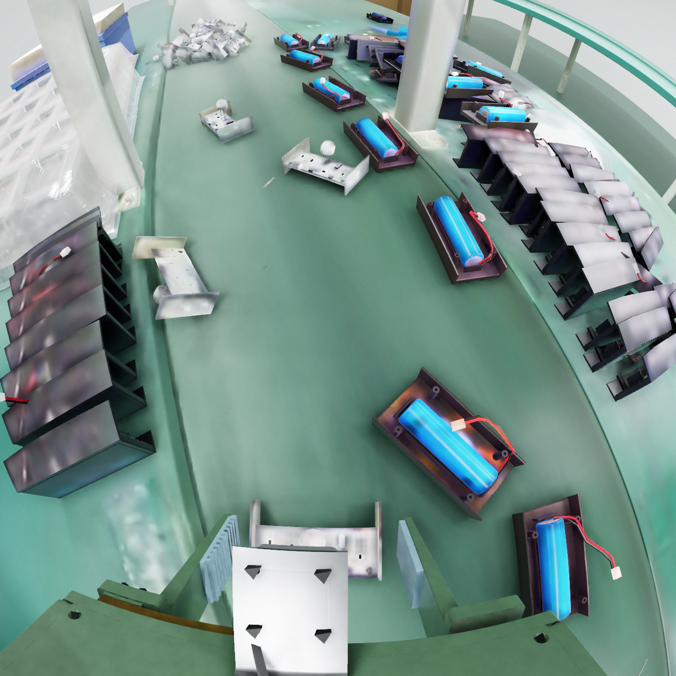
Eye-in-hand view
For the battery case near 561,563 versus the white circuit board near 341,170, closer to the camera is the battery case.
The white post near 97,125 has a depth from the camera of 0.208 metres.
Between point 117,374 and point 234,356, the one more in the foreground is point 117,374.
Measured from the camera, point 192,154 is 0.336 metres away.
Between the white post near 97,125 and point 135,599, the distance is 0.327 metres.
Comparing how far point 283,235 and point 135,599 are from the camera, the nearer is point 135,599.
